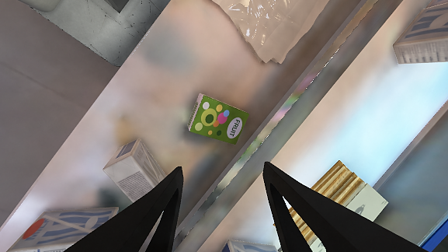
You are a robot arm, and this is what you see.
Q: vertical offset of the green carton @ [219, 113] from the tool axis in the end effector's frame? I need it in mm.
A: down by 15 millimeters
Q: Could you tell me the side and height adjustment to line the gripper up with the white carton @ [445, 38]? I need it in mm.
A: right by 256 millimeters, up by 92 millimeters
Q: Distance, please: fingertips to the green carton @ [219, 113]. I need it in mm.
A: 147 millimeters
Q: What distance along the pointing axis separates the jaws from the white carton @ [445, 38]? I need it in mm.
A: 102 millimeters
